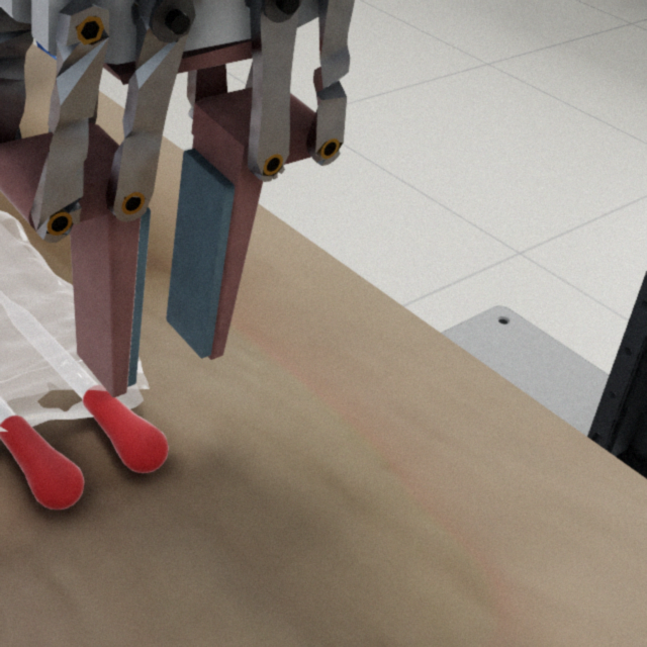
> checking depth order, point (531, 180) or the red dropper at (32, 453) nearer the camera?
Should be the red dropper at (32, 453).
> distance from camera to point (604, 224)?
About 2.025 metres.
> Camera distance of point (607, 314)?
Roughly 1.782 metres from the viewpoint.
> Am I right that point (39, 201) is closer to the camera than point (382, 182), or not? (Y/N)
Y
> Is point (324, 5) nearer than 0.4 metres to the camera or not? (Y/N)
Y
> quick q: point (278, 224) under 0.9 metres from the cam? (Y/N)
Y
> Roughly how far is the red dropper at (32, 453) from point (39, 201) in the actual scene?
approx 0.119 metres
